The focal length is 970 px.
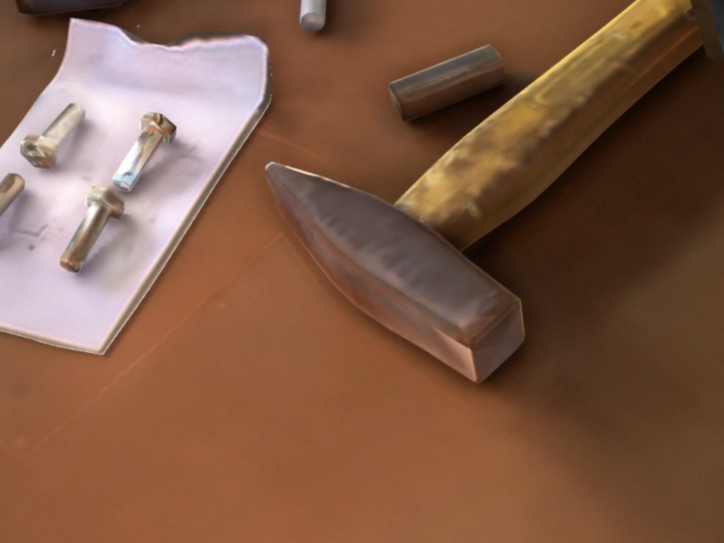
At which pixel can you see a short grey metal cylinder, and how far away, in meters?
(471, 69), 0.348 meters

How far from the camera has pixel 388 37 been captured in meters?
0.390

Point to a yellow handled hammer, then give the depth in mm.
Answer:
[507,160], 301 mm

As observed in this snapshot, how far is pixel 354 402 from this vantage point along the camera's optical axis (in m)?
0.282

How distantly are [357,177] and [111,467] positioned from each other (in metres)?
0.130

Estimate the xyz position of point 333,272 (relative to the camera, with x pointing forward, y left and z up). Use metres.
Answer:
(0.299, 0.009, 0.000)

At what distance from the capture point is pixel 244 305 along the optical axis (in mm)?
314

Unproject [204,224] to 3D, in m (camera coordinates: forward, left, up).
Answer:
(0.342, 0.056, 0.017)

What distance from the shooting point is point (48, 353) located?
1.042ft

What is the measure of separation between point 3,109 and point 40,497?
0.196 meters

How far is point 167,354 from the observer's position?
0.307 meters

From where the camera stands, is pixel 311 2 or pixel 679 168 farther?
pixel 311 2

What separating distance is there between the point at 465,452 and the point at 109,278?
0.142 metres

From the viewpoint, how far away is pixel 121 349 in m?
0.312

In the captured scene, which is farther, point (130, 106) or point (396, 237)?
point (130, 106)

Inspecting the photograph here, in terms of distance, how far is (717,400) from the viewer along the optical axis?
0.260 m

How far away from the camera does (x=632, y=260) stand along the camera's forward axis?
0.969 feet

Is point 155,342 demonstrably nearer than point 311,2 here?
Yes

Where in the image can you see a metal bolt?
(5, 193)

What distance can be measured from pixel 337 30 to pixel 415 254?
0.154 metres
